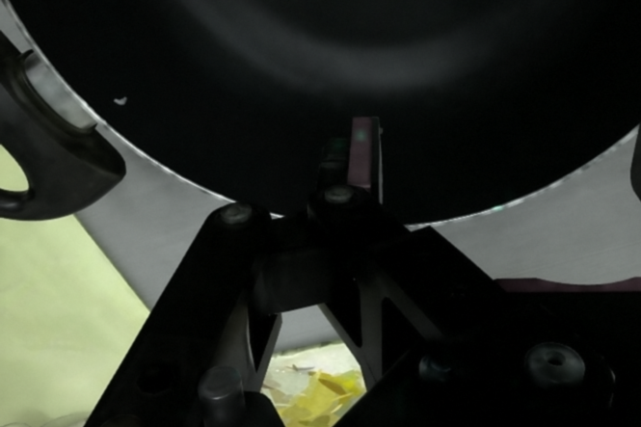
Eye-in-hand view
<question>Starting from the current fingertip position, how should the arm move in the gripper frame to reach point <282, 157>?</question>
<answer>Roughly 7.4 cm to the left, 5.9 cm down and 10.2 cm forward.</answer>
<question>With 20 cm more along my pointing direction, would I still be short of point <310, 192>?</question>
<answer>no</answer>
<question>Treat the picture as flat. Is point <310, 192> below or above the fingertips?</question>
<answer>In the picture, point <310, 192> is below the fingertips.</answer>
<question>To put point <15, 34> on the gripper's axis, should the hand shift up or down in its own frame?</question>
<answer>In the gripper frame, the vertical direction toward point <15, 34> is down.</answer>
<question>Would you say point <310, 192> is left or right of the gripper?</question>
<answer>Point <310, 192>? left.</answer>
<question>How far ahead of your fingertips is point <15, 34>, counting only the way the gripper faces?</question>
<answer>Close to 16.6 cm.</answer>
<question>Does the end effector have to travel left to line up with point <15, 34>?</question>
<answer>yes</answer>
